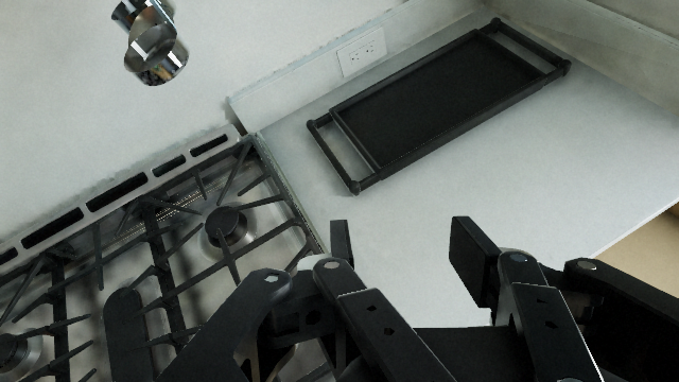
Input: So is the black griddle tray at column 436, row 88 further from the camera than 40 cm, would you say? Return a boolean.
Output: true
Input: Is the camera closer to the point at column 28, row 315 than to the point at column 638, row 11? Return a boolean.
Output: false
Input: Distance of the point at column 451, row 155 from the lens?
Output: 74.0 cm
